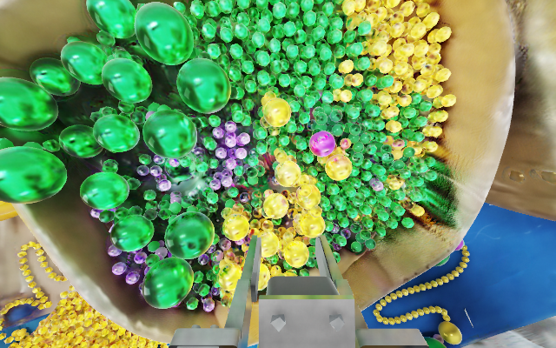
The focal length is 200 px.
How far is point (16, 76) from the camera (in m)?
0.22
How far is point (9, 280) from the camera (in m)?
0.34
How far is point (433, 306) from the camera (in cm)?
34.9
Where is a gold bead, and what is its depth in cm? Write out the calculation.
Position in the image: (278, 107)
Opposite edges: (263, 112), (291, 112)
Apparent size = 291 - 263 = 28 px
Real size: about 2.8 cm
Depth = focal length * real size / apparent size = 200 * 2.8 / 28 = 20.0 cm
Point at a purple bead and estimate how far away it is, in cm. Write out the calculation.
Position in the image: (321, 138)
Opposite edges: (309, 143), (335, 143)
Apparent size = 335 - 309 = 26 px
Real size: about 2.8 cm
Depth = focal length * real size / apparent size = 200 * 2.8 / 26 = 21.5 cm
